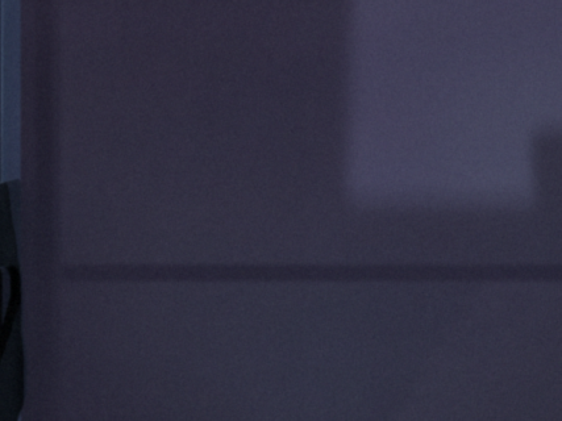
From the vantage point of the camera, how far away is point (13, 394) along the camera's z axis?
3.34 inches

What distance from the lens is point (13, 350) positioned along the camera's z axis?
0.278ft

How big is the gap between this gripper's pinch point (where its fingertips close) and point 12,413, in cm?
4.0

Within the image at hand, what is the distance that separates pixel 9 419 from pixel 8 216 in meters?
0.02

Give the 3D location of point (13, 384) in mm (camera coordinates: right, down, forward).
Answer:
(-29, 19, 85)

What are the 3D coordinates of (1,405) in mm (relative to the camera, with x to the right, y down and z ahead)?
(-29, 21, 82)

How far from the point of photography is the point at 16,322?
86 mm

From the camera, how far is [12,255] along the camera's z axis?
85 mm

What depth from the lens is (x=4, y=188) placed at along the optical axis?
8.6cm

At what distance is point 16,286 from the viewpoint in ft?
0.28

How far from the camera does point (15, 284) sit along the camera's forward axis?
0.09 meters

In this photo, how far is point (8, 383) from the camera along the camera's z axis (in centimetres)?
8.3

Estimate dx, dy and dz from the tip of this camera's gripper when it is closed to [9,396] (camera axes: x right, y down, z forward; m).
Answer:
(-0.034, 0.017, -0.009)

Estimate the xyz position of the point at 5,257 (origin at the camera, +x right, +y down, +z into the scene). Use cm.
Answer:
(-3.0, 0.5, 8.4)

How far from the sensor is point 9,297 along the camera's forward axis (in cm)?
8.6

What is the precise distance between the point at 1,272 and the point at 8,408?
0.01 meters
